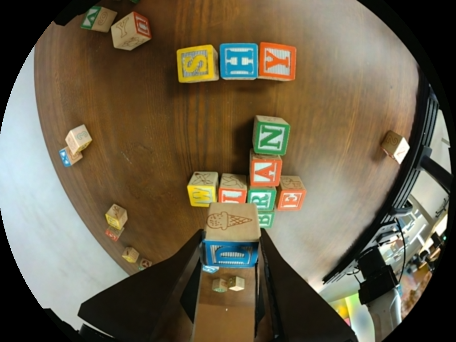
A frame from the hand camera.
**Find the left/right offset of the wooden block located at (201, 67) relative to the tips of the gripper. [centimeters]**
I'd say 2.6 cm to the left.

**how far forward along the approach axis is the wooden block located at (201, 67) relative to the finger tips
[centimeters]**
6.0 cm in the pointing direction.

